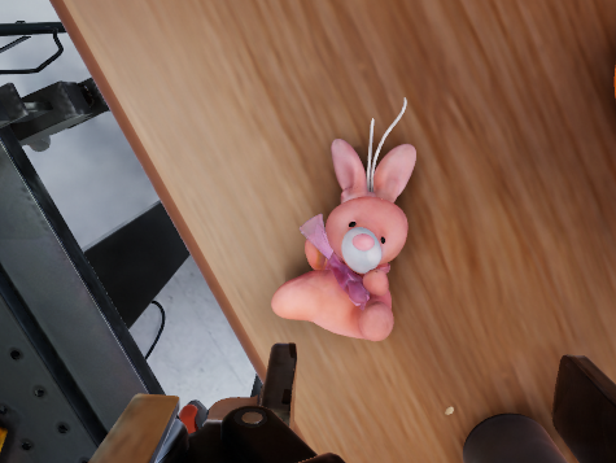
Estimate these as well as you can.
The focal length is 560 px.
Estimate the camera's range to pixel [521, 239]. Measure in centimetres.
25.6
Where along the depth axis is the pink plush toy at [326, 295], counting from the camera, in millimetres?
235
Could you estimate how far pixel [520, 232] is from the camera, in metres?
0.256
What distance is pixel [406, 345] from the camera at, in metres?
0.268
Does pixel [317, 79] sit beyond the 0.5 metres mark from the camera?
No
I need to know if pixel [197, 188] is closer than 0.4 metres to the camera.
Yes
